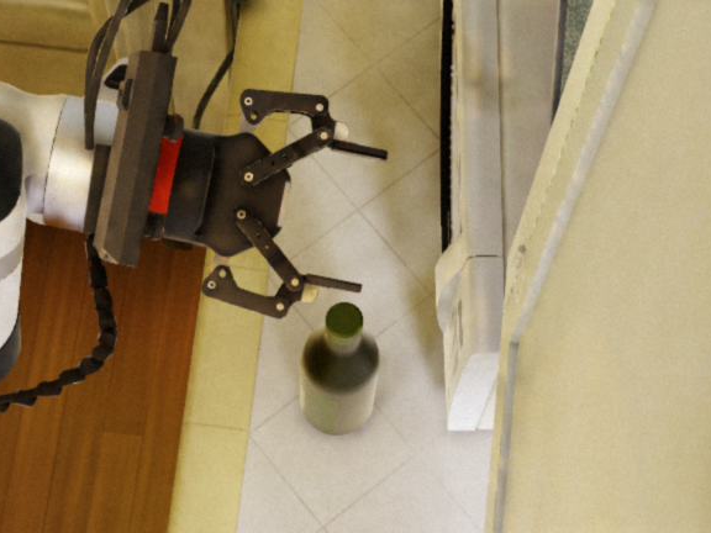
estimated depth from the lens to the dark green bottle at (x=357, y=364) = 5 ft
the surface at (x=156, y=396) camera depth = 8 ft
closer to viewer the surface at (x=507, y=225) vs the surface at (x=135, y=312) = The surface at (x=507, y=225)
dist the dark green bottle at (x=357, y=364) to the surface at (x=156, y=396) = 4 ft
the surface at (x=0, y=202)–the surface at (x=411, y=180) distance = 2 ft
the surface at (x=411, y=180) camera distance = 6 ft
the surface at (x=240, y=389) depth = 5 ft
